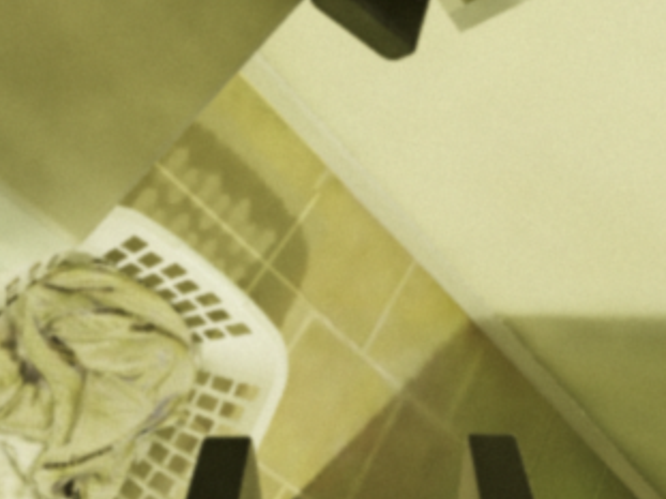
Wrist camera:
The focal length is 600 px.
**Question:** How much deeper does the surface at 435,219 sit in the image than the surface at 28,95, in millimeters? Just the number.
**Answer:** 1027

**Question:** What distance is there between the surface at 144,223 and the surface at 463,225, in millimeters? Just the number.
**Answer:** 654

**Question:** What's the z-distance of the crumpled cloth seen at 135,371 from the camera, in millimeters? Just the number.
**Answer:** 904

**Question:** How far do you reckon the surface at 435,219 is from the crumpled cloth seen at 135,371, in millimeters? Just the number.
**Answer:** 651

**Question:** Judging from the image, how far is the surface at 581,452 from the surface at 165,221, in millimeters? Just the number.
**Answer:** 1336

**Question:** Estimate the real-world distance between the surface at 639,131 and the surface at 28,95. Give it in millimeters. Just the number.
**Answer:** 803

